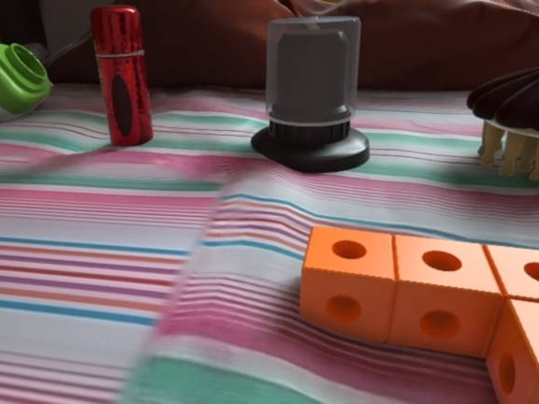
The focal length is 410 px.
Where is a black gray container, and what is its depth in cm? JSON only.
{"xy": [317, 141], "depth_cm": 19.2}
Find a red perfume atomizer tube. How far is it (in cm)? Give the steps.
Pixel: (123, 62)
Endpoints: (113, 5), (133, 145)
Size in the image = √((133 - 113)² + (145 - 5)²) = 141 px
Physical size ≈ 6.8 cm
Depth = focal length · physical size / size in the image = 410 · 6.8 / 141 = 19.8 cm
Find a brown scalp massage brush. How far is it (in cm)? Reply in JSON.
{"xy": [535, 96], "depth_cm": 15.8}
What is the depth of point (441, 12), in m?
0.293
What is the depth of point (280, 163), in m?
0.191
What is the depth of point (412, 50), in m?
0.289
